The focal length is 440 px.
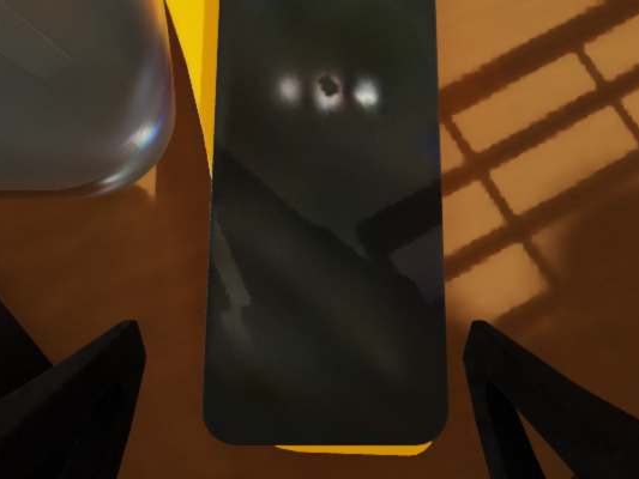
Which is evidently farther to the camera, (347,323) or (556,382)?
(347,323)

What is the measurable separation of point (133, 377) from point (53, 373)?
0.027 metres

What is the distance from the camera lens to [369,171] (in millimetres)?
135

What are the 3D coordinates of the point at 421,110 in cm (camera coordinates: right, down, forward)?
(3.2, -4.0, 13.7)

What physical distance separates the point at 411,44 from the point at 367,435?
119mm

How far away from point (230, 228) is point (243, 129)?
0.031 meters

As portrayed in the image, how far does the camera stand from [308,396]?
0.125 m

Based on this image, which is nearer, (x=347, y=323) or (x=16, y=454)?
(x=16, y=454)

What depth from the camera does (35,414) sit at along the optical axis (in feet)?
0.234

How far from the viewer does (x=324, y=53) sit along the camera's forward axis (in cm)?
14.0

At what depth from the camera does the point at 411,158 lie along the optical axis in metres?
0.135

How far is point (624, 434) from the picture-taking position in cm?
6.6

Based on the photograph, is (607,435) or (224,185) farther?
(224,185)

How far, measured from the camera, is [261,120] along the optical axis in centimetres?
13.6

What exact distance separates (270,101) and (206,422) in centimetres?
9.6

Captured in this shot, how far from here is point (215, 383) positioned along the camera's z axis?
0.125m

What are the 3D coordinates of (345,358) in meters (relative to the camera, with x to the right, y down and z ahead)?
(0.008, 0.034, 0.127)
